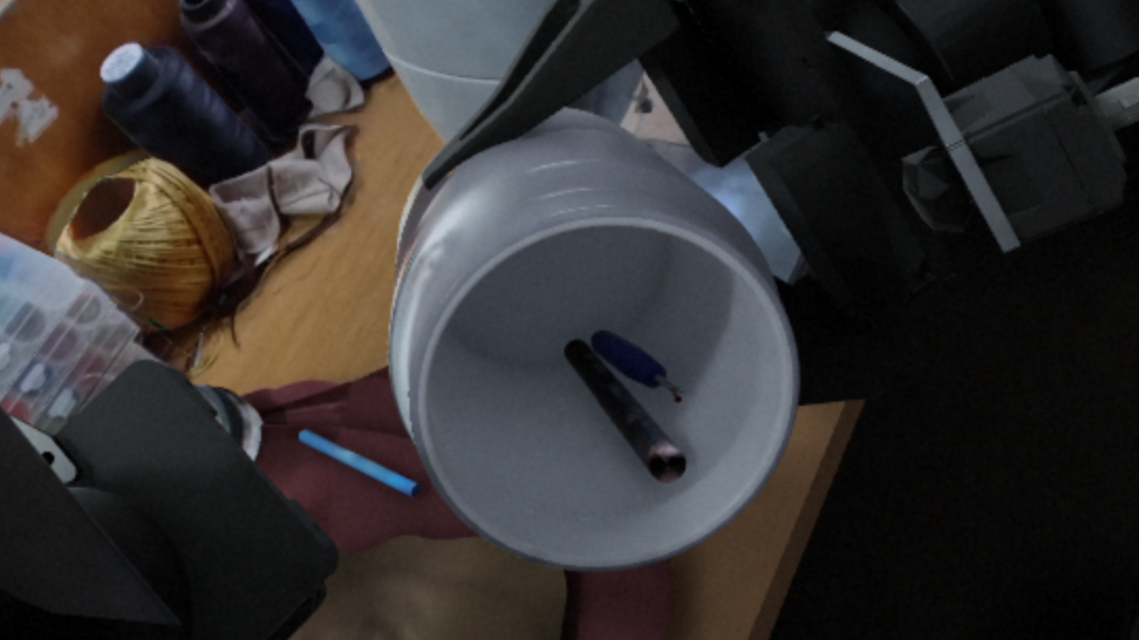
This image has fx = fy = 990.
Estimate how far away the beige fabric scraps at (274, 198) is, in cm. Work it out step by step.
Real span ≈ 9.6 cm
Edges: (230, 228), (344, 153)
Span in pixels = √((344 − 230)² + (228 − 153)²) = 136 px
Distance from the camera = focal length × real span / span in pixels = 990 × 9.6 / 136 = 69.9 cm
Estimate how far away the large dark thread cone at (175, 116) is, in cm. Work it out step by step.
Real span ≈ 12.0 cm
Edges: (111, 52), (235, 177)
Span in pixels = √((235 − 111)² + (177 − 52)²) = 176 px
Distance from the camera = focal length × real span / span in pixels = 990 × 12.0 / 176 = 67.5 cm
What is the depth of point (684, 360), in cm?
27.5
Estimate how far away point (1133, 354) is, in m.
1.118
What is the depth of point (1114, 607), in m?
0.996
